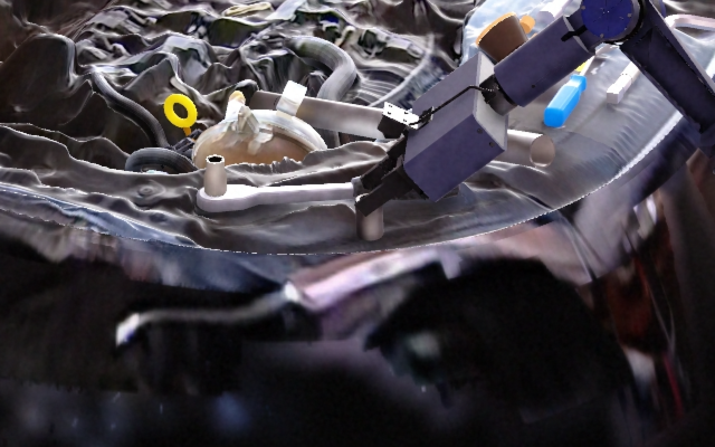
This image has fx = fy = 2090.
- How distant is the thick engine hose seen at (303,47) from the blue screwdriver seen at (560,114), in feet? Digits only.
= 1.4
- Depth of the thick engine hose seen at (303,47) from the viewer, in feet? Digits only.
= 8.2
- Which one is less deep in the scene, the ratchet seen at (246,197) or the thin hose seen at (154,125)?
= ratchet
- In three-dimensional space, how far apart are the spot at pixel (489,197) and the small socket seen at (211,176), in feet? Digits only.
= 0.9
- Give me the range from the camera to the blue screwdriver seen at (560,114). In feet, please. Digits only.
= 7.2
